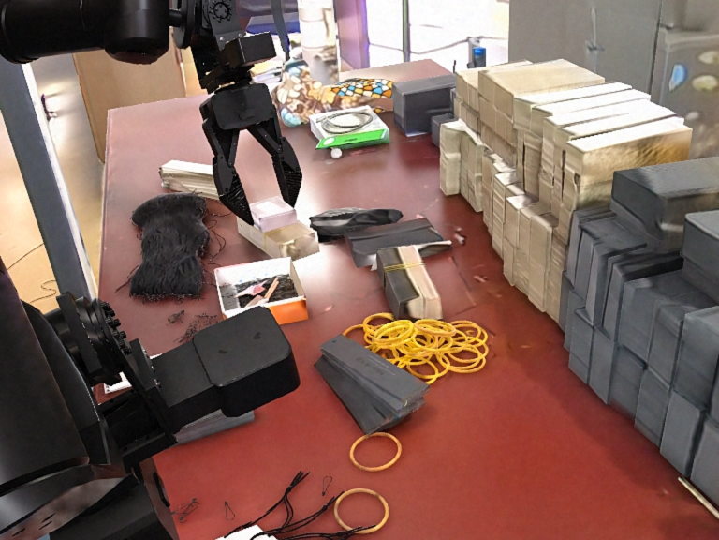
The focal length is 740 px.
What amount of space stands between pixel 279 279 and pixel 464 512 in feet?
1.399

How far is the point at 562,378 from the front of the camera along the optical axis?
0.749 metres

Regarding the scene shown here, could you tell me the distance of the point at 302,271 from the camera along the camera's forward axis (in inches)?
38.45

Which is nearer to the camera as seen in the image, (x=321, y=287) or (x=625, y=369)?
(x=625, y=369)

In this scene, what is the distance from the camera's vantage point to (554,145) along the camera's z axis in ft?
2.550

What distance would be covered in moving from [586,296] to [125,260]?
64.1cm

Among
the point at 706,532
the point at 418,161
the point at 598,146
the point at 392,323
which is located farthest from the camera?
the point at 418,161

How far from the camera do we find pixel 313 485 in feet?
2.135

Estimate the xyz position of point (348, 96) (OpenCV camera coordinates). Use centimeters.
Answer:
(-2.2, -34.9, 148.0)

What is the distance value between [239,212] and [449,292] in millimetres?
286

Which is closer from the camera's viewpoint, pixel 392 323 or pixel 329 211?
pixel 392 323

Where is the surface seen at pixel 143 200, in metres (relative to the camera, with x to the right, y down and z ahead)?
(-0.357, -0.116, 1.221)

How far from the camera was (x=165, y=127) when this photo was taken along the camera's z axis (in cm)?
154.1

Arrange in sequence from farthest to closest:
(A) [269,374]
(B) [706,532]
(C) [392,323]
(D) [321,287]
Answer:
(D) [321,287], (C) [392,323], (B) [706,532], (A) [269,374]

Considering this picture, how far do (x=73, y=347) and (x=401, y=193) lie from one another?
868 millimetres

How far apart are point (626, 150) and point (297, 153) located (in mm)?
738

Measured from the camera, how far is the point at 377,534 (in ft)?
1.965

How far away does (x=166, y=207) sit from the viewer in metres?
1.135

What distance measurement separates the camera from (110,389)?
77.8 cm

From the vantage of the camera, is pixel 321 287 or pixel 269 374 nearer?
pixel 269 374

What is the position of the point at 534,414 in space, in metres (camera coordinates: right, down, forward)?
(0.167, 0.139, 0.706)

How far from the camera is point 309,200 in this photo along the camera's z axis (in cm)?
117.0

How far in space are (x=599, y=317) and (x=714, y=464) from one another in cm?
16.6
